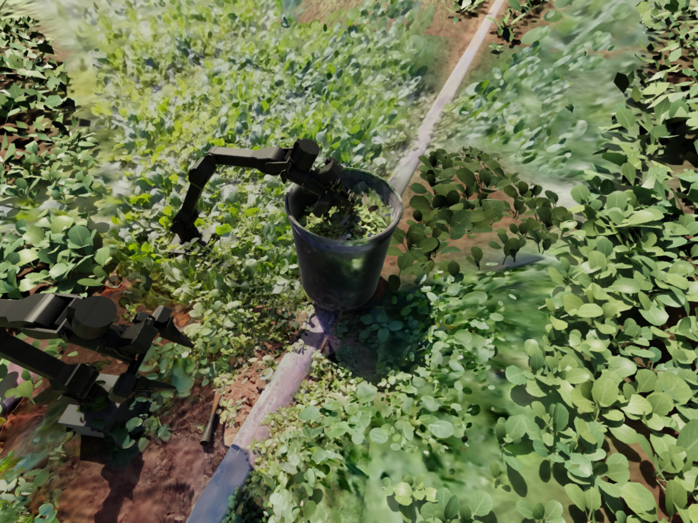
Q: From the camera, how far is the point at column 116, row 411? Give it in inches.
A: 38.5
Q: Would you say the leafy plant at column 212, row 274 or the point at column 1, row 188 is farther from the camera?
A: point at column 1, row 188
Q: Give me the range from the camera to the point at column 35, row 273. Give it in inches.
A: 53.2
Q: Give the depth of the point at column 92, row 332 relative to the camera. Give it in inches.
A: 24.2
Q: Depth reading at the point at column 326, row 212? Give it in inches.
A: 43.5
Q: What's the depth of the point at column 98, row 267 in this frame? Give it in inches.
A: 53.8
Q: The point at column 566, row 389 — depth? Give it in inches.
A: 40.7
